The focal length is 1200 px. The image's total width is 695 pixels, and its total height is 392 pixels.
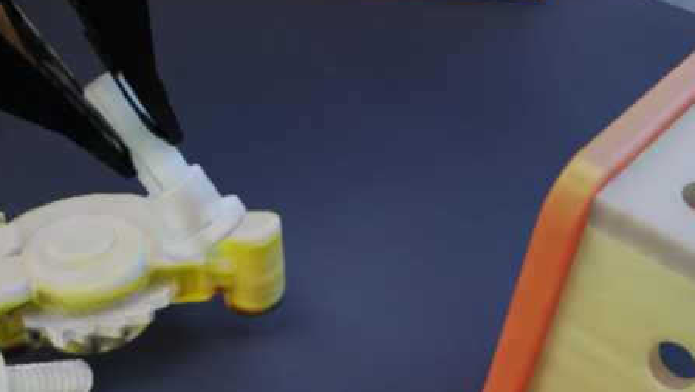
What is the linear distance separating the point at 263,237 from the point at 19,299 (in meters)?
0.09

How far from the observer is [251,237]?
1.546ft

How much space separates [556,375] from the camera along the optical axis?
0.38 meters

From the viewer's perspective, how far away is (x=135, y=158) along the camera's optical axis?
0.34m

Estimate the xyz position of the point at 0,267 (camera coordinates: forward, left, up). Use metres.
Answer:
(0.468, 0.131, -0.027)

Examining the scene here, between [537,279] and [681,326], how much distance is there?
0.148ft

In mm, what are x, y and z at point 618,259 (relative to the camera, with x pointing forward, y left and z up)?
(353, -81, -19)

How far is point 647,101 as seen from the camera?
1.248ft

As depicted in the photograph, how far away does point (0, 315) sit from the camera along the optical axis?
18.68 inches

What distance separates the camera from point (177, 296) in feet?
1.59

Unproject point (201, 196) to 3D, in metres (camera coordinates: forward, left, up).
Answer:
(0.349, 0.042, 0.000)

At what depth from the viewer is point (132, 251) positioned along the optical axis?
18.49 inches

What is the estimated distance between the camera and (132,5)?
29.7cm

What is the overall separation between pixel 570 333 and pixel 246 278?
0.507 ft

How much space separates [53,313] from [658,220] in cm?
23.8

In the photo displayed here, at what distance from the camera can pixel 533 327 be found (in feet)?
1.22
